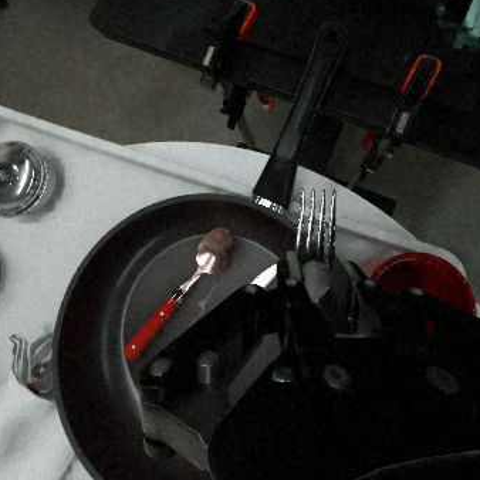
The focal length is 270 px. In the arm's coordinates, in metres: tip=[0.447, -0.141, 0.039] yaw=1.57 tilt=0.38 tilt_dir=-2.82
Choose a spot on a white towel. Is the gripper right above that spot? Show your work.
White towel: pixel (30, 422)
Where the gripper would land: (305, 256)
Offset right in the picture ~ -0.297 m
Offset up in the picture ~ -0.187 m
Picture right, in the arm's axes = (cos(yaw), sin(yaw)) = (cos(1.57), sin(1.57)) = (0.001, 1.000)
Picture up, in the arm's axes = (-sin(yaw), cos(yaw)) = (-1.000, 0.001)
Move = offset right * picture right + offset up * picture up = -0.297 * (0.001, 1.000) + (-0.187) * (-1.000, 0.001) = (0.187, -0.297) m
Goal = tip + move = (0.447, -0.141) + (0.187, -0.297) = (0.634, -0.438) m
Distance to move = sqrt(0.187**2 + (-0.297)**2) = 0.351 m
Lined up (within 0.02 m)? 0.351 >= 0.02, so no
